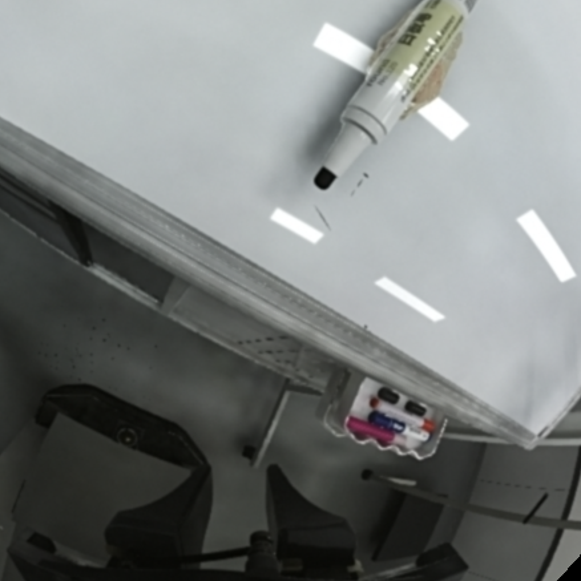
**Question:** Robot, how far are your fingertips from the spot at x=250, y=322?
**Answer:** Looks like 22.8 centimetres.

**Question:** What lateral correction lines the TCP up with the spot at x=251, y=355?
**Answer:** My estimate is 0.2 centimetres right.

**Question:** From the fingertips, how far forward (along the gripper axis) is the spot at x=92, y=515?
**Answer:** About 21.3 centimetres.

